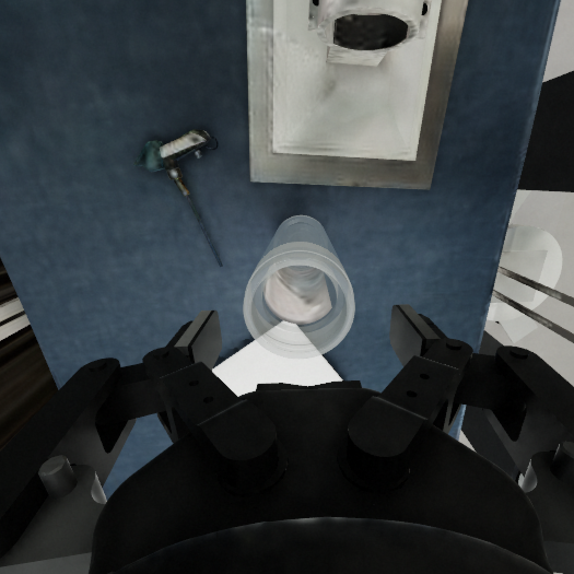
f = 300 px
- Where do I need to move, side to side and up and down, to be pointing at the clear cylinder at pixel <288, 248> in millimeters?
- left by 9 millimetres; up by 31 millimetres
- Where do I need to move, side to side and up and down, to be pointing at the surface at <284, 80> in millimeters?
- left by 16 millimetres; up by 154 millimetres
- Where do I need to move, side to side and up and down, to be pointing at the surface at <354, 43> in millimeters?
- right by 40 millimetres; up by 165 millimetres
